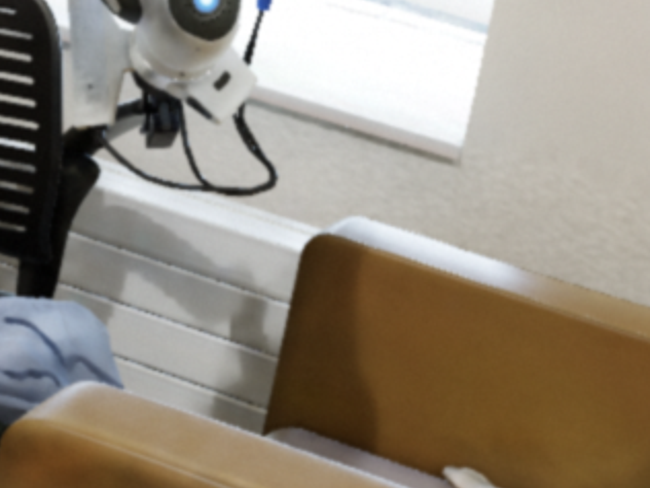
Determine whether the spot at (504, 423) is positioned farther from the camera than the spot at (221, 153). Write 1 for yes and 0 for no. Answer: 0
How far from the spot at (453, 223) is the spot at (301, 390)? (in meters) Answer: About 0.33 meters.
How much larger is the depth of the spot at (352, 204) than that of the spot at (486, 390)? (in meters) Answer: About 0.30 meters.
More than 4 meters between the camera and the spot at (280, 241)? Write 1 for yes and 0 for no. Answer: 0
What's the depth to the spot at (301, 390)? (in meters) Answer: About 2.01 meters.
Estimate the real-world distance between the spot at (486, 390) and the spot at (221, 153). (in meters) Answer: About 0.56 meters.
